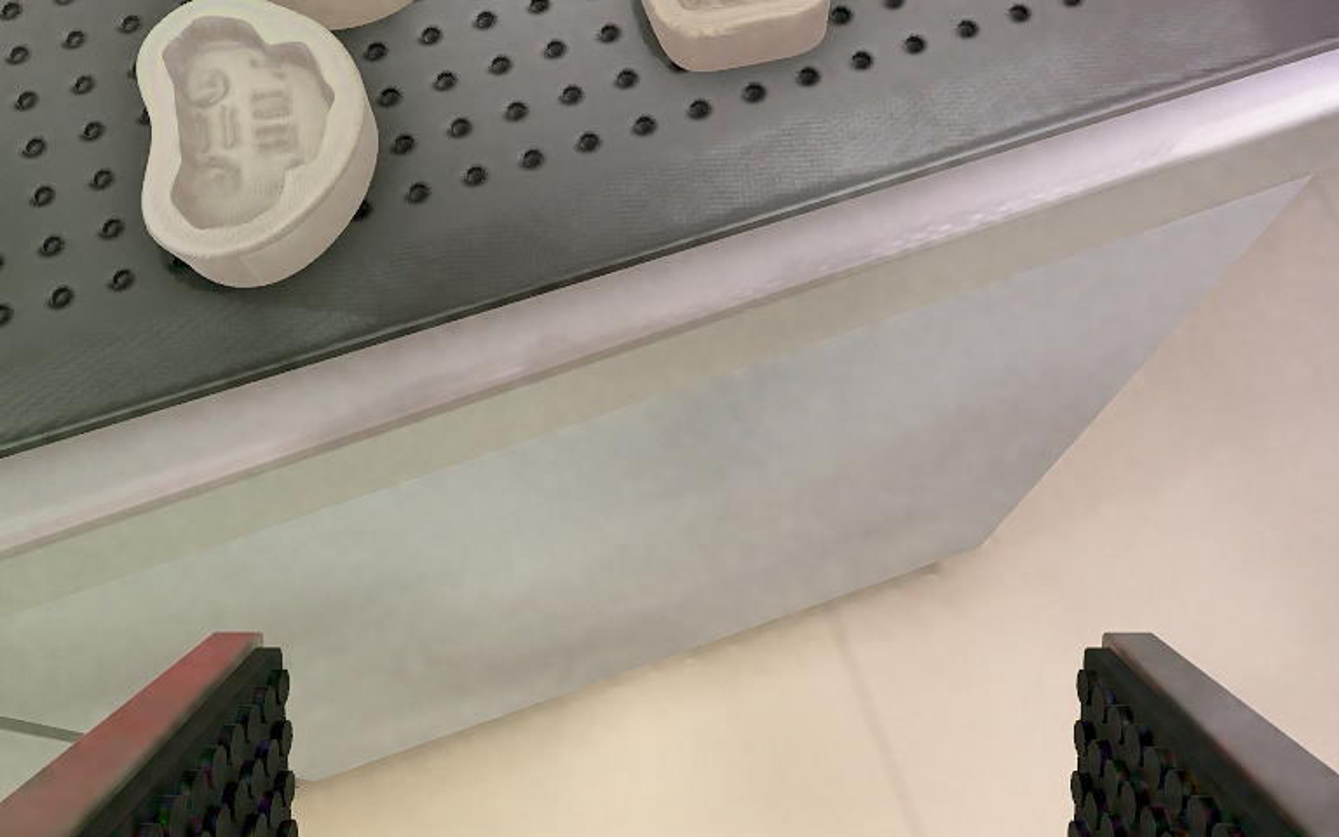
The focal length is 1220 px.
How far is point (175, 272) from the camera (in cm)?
25.9
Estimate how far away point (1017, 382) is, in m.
0.564
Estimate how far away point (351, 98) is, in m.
0.256
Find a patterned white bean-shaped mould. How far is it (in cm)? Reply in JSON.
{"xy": [283, 178], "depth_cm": 25.0}
